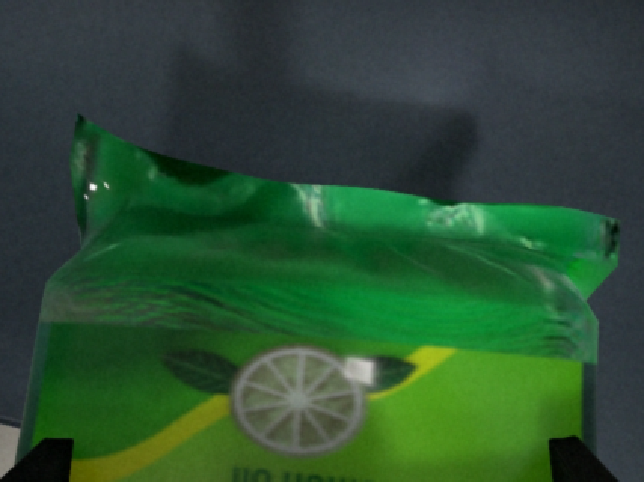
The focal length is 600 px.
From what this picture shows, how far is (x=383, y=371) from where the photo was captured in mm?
108

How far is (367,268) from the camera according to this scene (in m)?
0.118

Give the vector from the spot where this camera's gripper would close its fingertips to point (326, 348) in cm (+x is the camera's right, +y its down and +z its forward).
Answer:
(0.2, -1.6, -2.3)

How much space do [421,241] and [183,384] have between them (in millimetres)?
58

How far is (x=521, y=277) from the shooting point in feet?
0.390

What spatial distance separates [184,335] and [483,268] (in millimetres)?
60

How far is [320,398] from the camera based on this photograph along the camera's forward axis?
0.108m

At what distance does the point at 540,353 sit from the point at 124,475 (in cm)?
7.9

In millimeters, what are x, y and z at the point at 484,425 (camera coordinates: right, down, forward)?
(29, 33, 107)

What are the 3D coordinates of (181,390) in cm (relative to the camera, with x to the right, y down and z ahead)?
(-2.6, 2.7, 11.0)

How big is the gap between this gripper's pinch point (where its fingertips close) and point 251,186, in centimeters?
5.1

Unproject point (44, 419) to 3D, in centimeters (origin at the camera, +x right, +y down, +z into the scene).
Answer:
(-5.1, 3.3, 11.1)

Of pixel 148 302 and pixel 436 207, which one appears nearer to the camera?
pixel 148 302

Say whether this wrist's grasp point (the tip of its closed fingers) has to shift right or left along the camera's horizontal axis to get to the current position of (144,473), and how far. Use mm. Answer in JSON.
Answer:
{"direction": "left", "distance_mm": 31}

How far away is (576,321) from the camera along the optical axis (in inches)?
4.40

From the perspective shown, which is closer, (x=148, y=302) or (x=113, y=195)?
(x=148, y=302)

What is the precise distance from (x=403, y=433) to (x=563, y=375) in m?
0.031

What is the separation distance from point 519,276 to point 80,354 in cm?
8.5

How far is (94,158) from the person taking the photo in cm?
13.3

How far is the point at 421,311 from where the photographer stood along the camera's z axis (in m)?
0.110

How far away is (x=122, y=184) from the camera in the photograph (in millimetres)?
135

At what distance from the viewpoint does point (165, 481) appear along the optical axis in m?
0.109

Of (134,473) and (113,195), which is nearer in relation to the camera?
(134,473)

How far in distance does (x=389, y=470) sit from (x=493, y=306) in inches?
1.38
